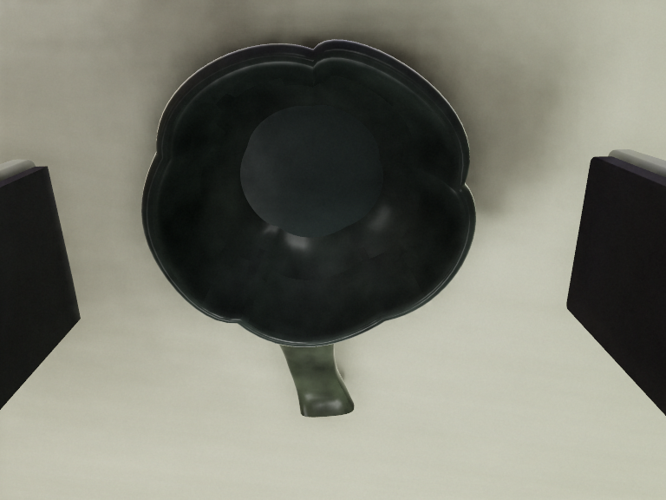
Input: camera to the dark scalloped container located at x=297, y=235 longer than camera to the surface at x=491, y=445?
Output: No.
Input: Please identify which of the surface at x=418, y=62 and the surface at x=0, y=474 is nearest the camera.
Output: The surface at x=418, y=62.
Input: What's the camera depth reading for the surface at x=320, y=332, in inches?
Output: 4.8 in.
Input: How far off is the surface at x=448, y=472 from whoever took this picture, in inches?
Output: 7.6 in.
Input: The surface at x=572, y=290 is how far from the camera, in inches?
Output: 3.7 in.
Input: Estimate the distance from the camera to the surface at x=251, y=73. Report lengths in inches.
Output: 3.7 in.
